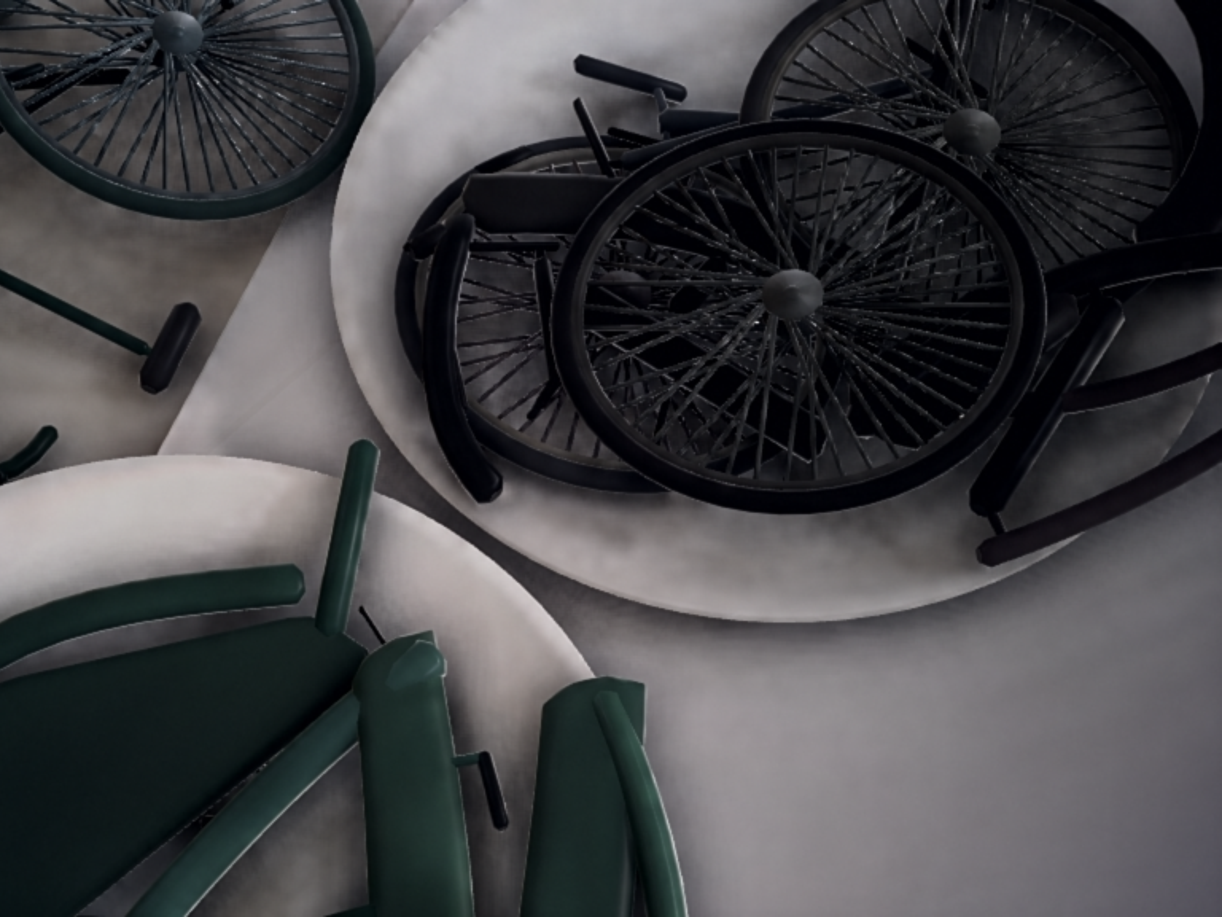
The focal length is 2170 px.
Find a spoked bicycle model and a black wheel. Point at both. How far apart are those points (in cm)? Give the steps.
Spoked bicycle model: pixel (166, 54), depth ≈ 34.4 cm
Black wheel: pixel (793, 312), depth ≈ 29.4 cm
Difference across the image ≈ 10.1 cm
Depth difference = 34.4 - 29.4 = 5.0 cm
Total distance = sqrt(difference across the image^2 + depth difference^2) = sqrt(10.1^2 + 5.0^2) = 11.3 cm
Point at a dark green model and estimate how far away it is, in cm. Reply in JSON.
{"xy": [123, 757], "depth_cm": 28.3}
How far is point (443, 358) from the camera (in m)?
0.304
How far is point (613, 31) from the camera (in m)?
0.349
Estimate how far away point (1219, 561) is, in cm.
30.0
